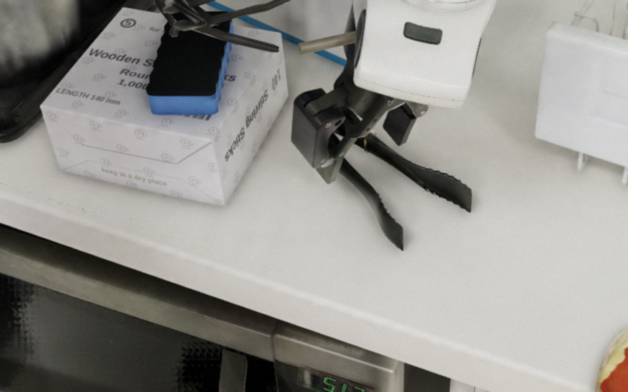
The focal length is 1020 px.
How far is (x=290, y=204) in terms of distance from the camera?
30.78 inches

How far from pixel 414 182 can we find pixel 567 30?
165 mm

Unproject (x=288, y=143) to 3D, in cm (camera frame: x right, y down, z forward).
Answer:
(-2.1, -4.3, 83.4)

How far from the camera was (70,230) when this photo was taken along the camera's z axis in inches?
31.29

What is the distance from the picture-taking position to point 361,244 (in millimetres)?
748

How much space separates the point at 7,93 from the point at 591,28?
523 millimetres

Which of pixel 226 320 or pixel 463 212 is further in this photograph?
pixel 226 320

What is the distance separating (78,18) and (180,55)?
17.8 centimetres

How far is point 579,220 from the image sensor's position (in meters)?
0.76

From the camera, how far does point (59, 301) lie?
0.92m

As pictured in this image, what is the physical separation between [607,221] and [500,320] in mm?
127

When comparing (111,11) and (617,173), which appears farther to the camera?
(111,11)

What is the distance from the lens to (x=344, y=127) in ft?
2.29

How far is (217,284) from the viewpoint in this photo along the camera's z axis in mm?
754

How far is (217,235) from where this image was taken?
76.2 cm

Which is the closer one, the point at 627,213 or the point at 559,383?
the point at 559,383

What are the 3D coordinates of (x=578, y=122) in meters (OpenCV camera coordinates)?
(0.193, -0.054, 0.745)
